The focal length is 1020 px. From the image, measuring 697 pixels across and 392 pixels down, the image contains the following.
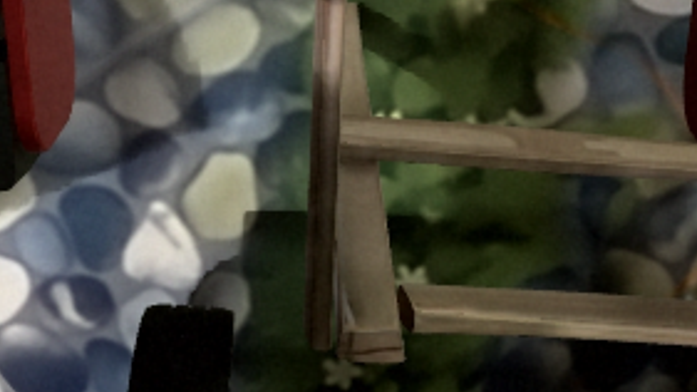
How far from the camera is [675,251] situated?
1.945ft

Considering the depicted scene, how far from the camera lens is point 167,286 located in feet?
1.894

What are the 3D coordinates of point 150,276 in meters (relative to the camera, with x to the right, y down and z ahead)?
(-0.112, 0.045, 0.574)

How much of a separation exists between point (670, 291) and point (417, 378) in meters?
0.157

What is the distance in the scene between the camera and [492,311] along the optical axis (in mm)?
333

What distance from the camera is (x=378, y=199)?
1.257 ft

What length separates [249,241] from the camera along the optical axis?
572mm

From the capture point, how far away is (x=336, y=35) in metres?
0.289

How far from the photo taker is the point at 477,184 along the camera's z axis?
57.1cm

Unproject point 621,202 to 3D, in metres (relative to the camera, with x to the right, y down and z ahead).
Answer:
(0.155, 0.003, 0.580)

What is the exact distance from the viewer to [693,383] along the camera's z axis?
622mm

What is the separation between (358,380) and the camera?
605mm

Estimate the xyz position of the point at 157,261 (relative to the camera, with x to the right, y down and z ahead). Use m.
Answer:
(-0.107, 0.037, 0.572)
